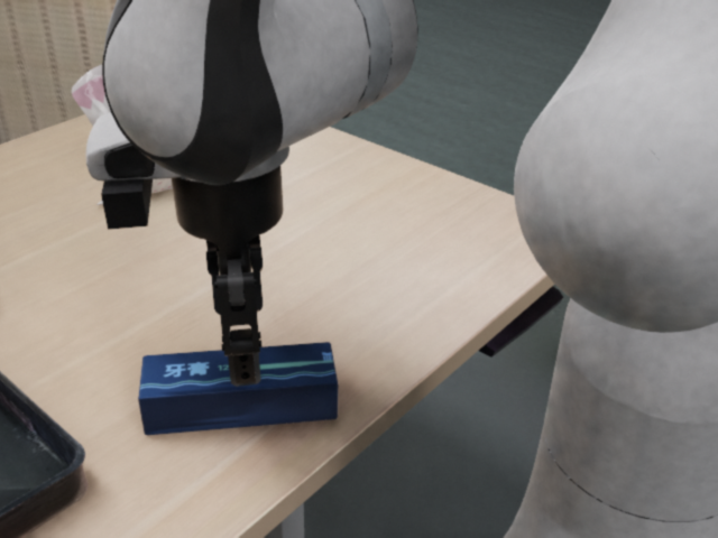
How far away from the viewer does the dark blue box located at (x=205, y=396) sit?
64.1 centimetres
How far away from the viewer does the spot at pixel (x=254, y=230) sit?
55.8 centimetres
How far away from the viewer does the spot at pixel (x=103, y=243) sit?
89.0 centimetres
